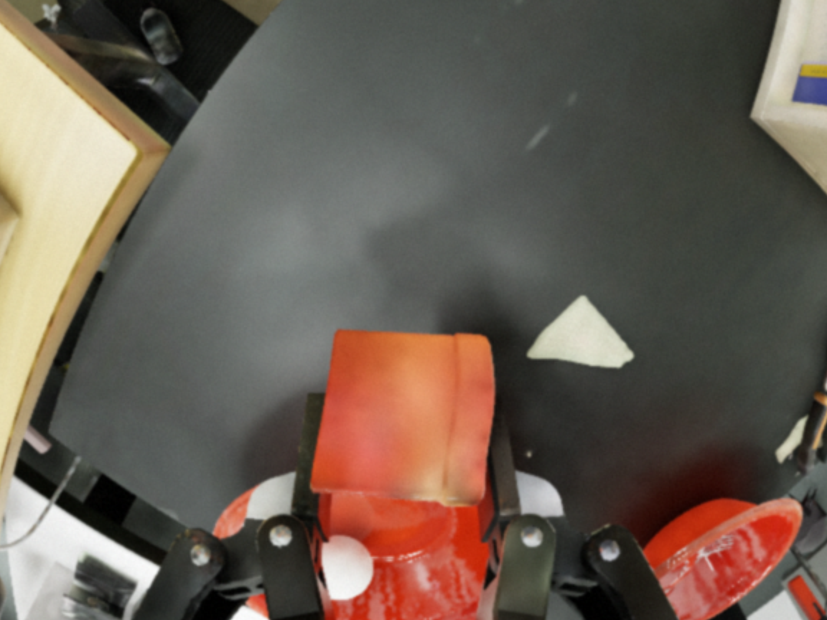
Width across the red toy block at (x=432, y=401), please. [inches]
Around 1.6 in.
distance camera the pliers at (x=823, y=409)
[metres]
Around 0.208 m.
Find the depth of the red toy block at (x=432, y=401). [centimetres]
Around 11.0 cm.
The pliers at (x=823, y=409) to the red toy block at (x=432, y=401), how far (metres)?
Around 0.317 m.
